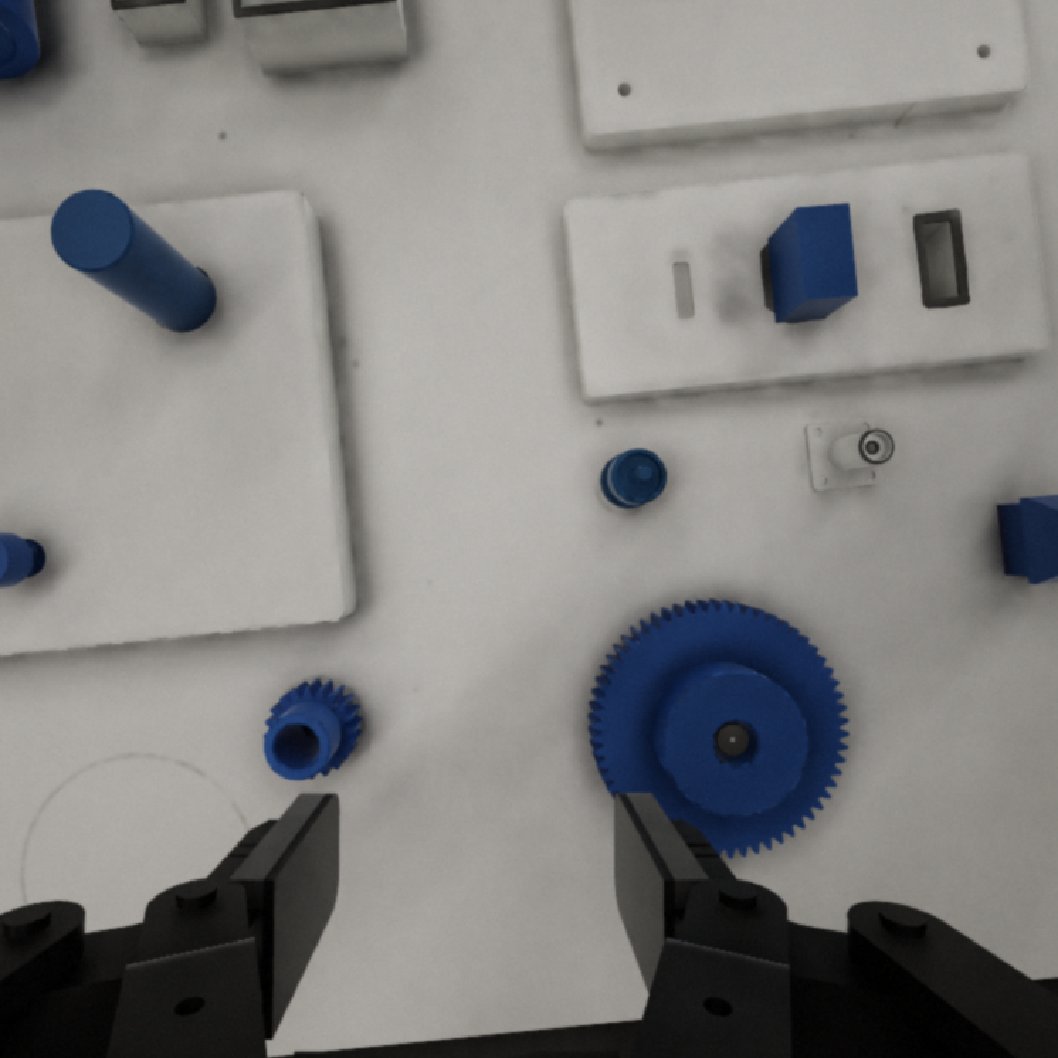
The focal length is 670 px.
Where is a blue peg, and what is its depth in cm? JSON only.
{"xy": [109, 248], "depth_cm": 12.6}
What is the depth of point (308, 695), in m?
0.163
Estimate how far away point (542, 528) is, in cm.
17.4
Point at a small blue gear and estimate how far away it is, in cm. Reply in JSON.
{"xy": [316, 698], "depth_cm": 16.3}
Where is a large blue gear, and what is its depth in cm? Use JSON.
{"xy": [657, 739], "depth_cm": 15.9}
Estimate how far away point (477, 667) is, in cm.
17.4
